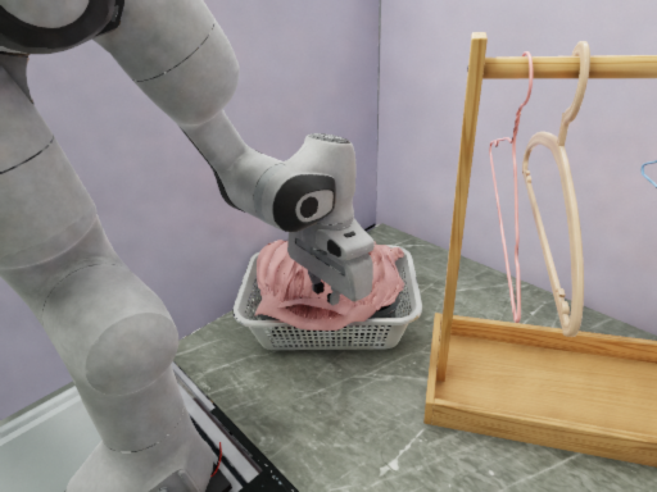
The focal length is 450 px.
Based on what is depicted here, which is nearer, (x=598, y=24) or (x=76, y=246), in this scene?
(x=76, y=246)

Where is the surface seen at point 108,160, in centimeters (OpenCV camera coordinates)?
(-37.8, -14.7, 76.7)

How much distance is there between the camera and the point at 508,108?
0.936m

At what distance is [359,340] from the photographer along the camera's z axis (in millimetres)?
880

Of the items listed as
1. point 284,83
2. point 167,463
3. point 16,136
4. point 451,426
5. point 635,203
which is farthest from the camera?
point 284,83

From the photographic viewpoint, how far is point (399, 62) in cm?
108.6

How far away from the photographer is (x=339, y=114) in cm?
109.4

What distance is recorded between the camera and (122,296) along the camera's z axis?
1.466ft

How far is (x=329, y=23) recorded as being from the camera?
979mm

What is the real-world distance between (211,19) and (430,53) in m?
0.695

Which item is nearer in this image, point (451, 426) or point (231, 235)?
point (451, 426)

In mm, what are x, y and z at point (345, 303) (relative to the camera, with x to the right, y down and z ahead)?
(32, 107, 835)

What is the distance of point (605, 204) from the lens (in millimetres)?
871

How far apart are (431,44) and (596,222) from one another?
521 millimetres

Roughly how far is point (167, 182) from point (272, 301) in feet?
1.002

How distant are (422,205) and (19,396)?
3.223 ft

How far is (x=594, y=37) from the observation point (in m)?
0.778
